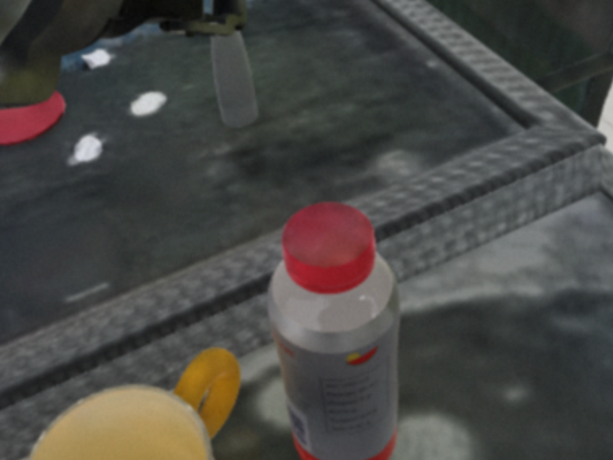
Query: Which one is more in the foreground, the spot at (296, 349) or the spot at (216, 349)?
Result: the spot at (296, 349)
Query: distance camera the plastic drink bottle at pixel (331, 360)
Result: 30 centimetres
Query: If I'm looking through this camera, how far away is the spot at (481, 4)?
Result: 101 centimetres
Query: How far is it from the spot at (481, 4) over to the spot at (296, 349)?
Result: 83 centimetres
Query: How far does the spot at (304, 397) lie from the point of view of this shot?
Result: 34 centimetres
Query: What distance is the spot at (381, 436) from the camera at?
Result: 37 centimetres
Query: From the camera, how far is the spot at (228, 359)?
Result: 39 centimetres
